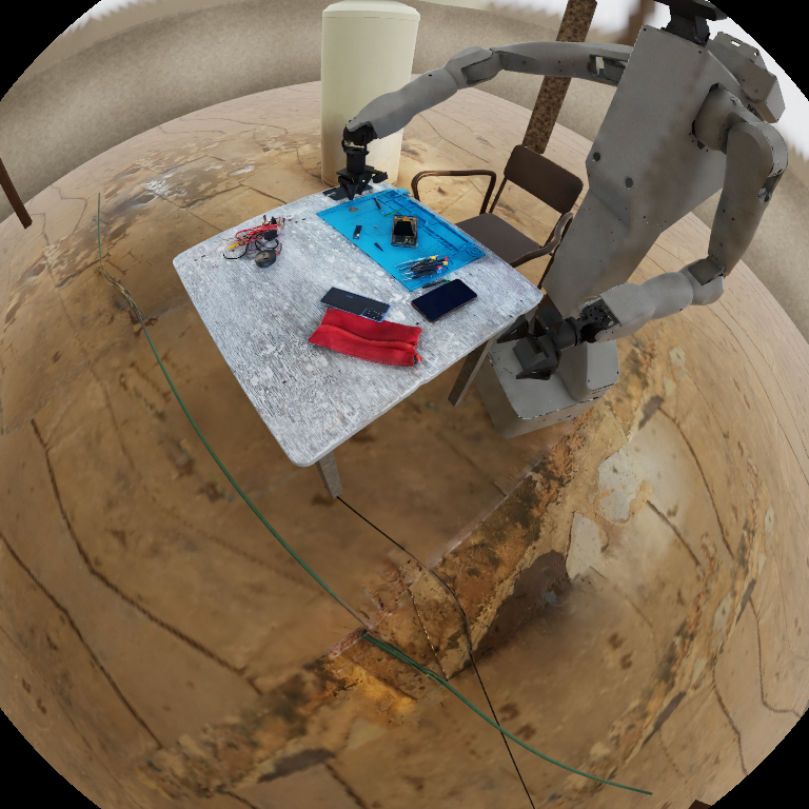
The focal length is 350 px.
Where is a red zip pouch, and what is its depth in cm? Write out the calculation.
Location: (338, 336)
Endpoints: (318, 327), (414, 349)
Apparent size = √((414 − 318)² + (349 − 327)²) = 98 px
Actual size ≈ 21.9 cm
Depth = focal length × actual size / apparent size = 350 × 21.9 / 98 = 78.2 cm
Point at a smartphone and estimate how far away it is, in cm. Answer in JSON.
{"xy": [454, 292], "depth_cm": 85.6}
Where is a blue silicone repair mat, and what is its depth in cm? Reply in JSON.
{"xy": [461, 254], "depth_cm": 94.6}
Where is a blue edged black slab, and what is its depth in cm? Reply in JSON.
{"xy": [355, 304], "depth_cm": 80.3}
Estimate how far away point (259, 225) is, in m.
0.92
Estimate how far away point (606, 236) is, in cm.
73.3
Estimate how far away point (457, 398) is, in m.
1.44
